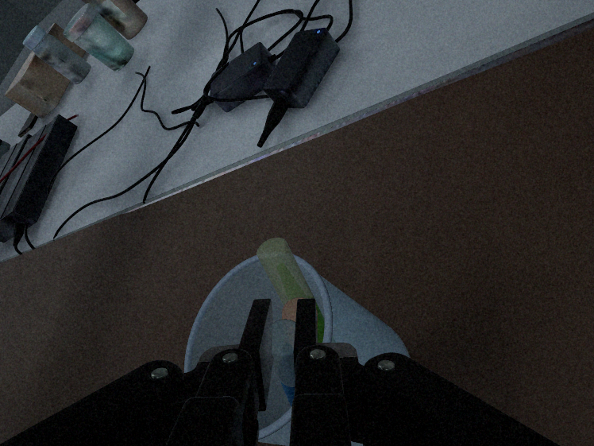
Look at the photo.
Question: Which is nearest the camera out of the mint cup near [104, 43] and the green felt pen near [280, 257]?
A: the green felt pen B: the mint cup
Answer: A

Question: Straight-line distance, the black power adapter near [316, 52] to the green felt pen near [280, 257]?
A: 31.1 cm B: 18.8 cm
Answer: A

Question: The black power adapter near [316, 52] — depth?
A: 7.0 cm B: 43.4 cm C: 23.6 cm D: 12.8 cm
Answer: B

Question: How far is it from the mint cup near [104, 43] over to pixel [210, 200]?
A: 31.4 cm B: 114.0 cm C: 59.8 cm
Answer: C

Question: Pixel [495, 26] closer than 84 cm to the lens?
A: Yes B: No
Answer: A

